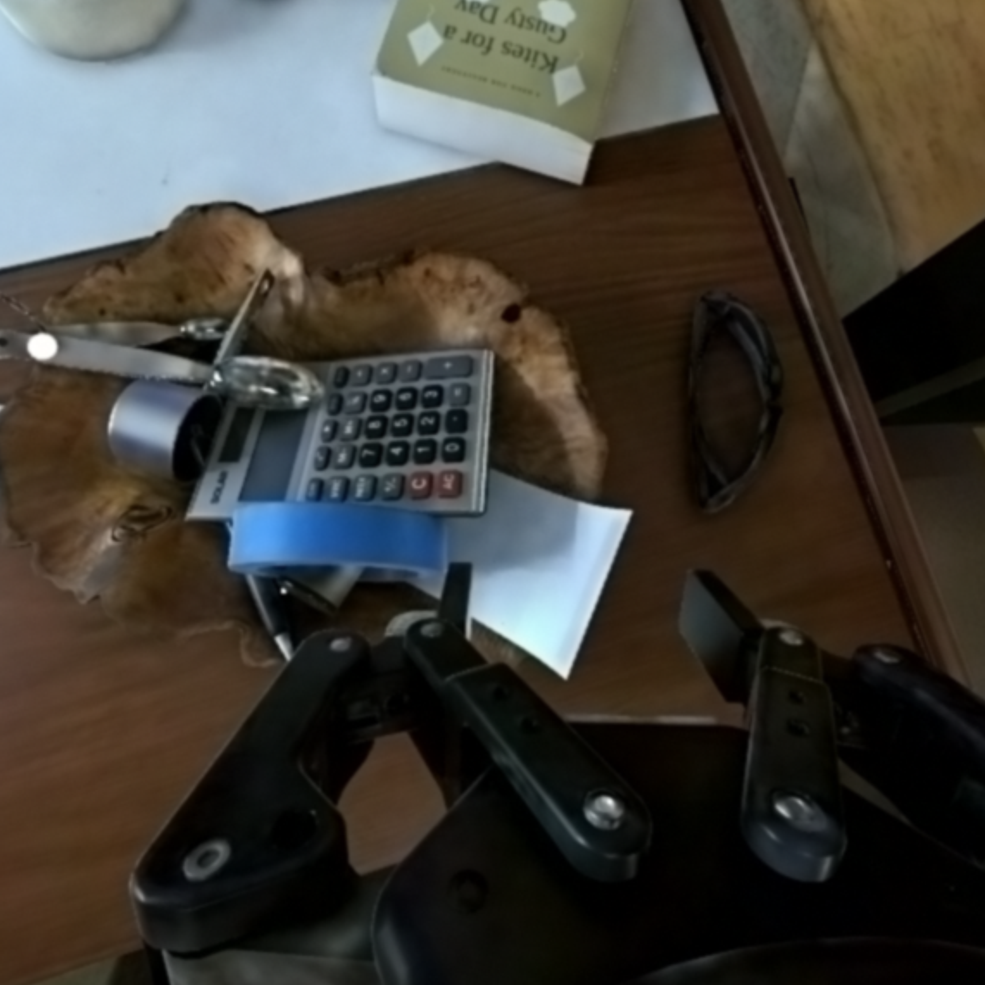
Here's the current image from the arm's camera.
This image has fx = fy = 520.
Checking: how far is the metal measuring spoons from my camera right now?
The metal measuring spoons sits about 246 millimeters away.

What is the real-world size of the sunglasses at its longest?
About 117 millimeters, I think.

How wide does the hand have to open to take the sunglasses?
54 millimeters wide.

